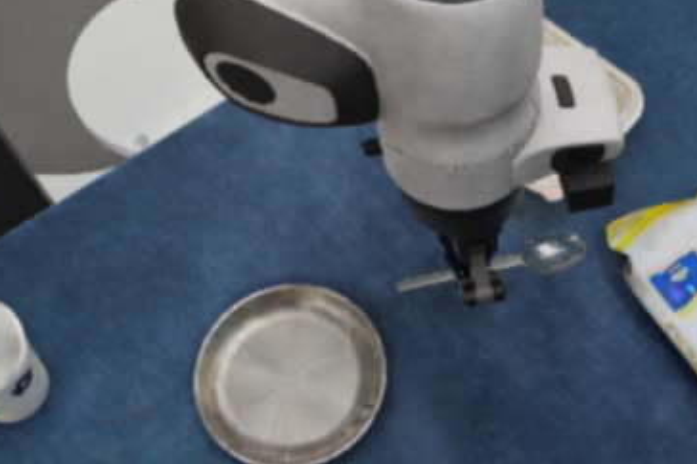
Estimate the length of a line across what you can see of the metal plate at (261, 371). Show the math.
True span ≈ 13.8 cm
Edges: (193, 376), (386, 376)
Span in the image = 386 − 193 = 193 px
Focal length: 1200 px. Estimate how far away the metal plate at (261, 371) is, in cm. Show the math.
Depth = focal length × true span / span in the image = 1200 × 13.8 / 193 = 85.8 cm
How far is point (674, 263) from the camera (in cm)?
83.8
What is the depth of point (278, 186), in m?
0.93
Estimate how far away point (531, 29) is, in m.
0.54
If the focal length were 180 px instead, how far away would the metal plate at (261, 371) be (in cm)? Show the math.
Depth = focal length × true span / span in the image = 180 × 13.8 / 193 = 12.9 cm
